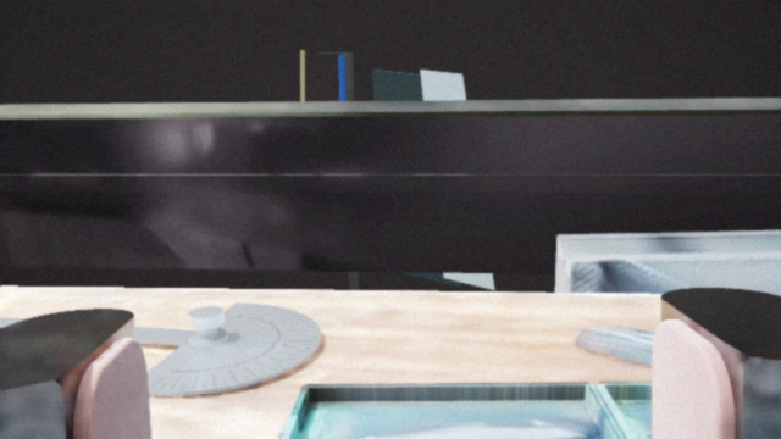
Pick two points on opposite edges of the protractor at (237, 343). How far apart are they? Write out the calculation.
Actual span ~ 6.4 cm
Edge pixels: (163, 358), (319, 327)
Span in pixels = sqrt((319 - 163)**2 + (358 - 327)**2) = 159 px
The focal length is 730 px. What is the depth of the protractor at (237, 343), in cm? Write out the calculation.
Distance = focal length * actual span / span in pixels = 730 * 6.4 / 159 = 29.4 cm
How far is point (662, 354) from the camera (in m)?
0.125
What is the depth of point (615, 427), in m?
0.214
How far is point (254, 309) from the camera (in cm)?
33.6
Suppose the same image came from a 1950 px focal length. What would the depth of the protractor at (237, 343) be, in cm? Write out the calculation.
Distance = focal length * actual span / span in pixels = 1950 * 6.4 / 159 = 78.5 cm
